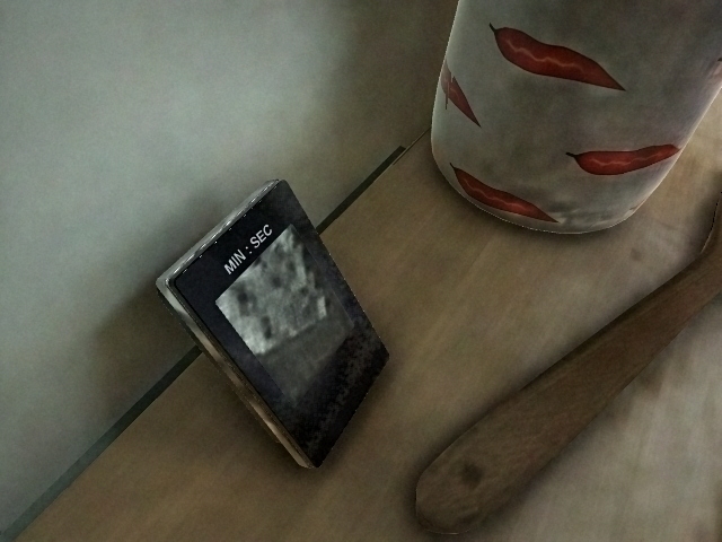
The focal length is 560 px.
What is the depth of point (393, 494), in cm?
20.9
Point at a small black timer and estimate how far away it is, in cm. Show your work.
Location: (292, 369)
Opposite edges: (224, 379), (346, 281)
Apparent span = √((346 - 224)² + (379 - 281)²) = 156 px
Real span ≈ 5.7 cm
Distance from the camera = focal length × real span / apparent span = 560 × 5.7 / 156 = 20.5 cm
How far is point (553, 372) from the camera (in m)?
0.238
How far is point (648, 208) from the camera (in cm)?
32.8
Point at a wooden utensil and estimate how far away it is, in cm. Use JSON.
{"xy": [459, 504], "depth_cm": 19.9}
